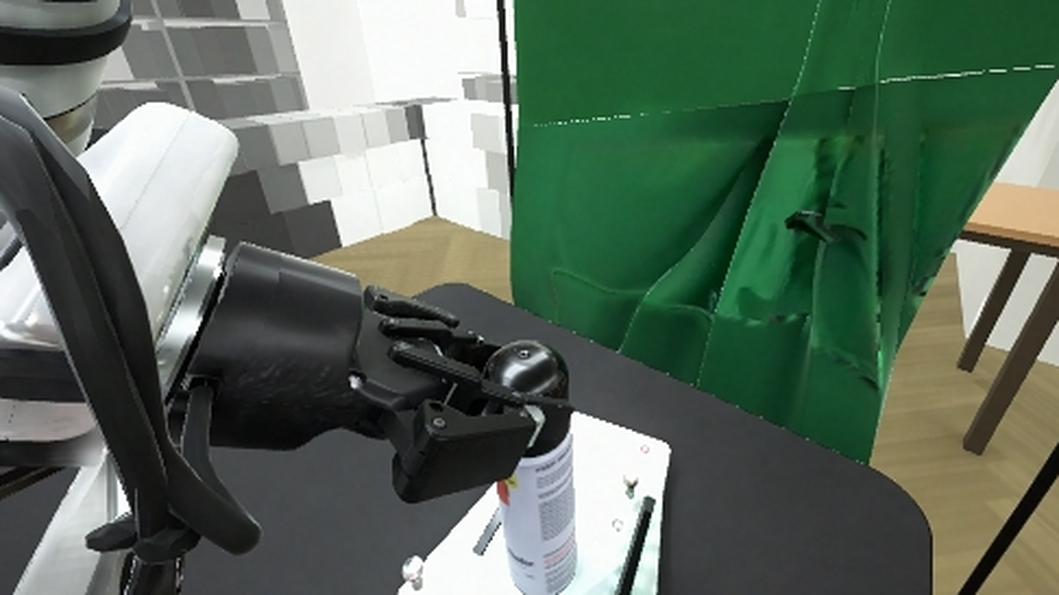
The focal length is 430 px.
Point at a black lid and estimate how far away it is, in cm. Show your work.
Position in the image: (545, 380)
Endpoints: (490, 358), (568, 374)
Apparent size = √((568 − 490)² + (374 − 358)²) = 80 px
Actual size ≈ 4.6 cm
Depth = focal length × actual size ÷ apparent size = 430 × 4.6 ÷ 80 = 24.7 cm
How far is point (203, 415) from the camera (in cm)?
12.2
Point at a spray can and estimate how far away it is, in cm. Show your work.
Position in the image: (554, 561)
Endpoints: (499, 513), (574, 510)
Apparent size = √((574 − 499)² + (513 − 510)²) = 75 px
Actual size ≈ 4.9 cm
Depth = focal length × actual size ÷ apparent size = 430 × 4.9 ÷ 75 = 28.1 cm
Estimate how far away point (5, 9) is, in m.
0.123
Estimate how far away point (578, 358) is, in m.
0.572
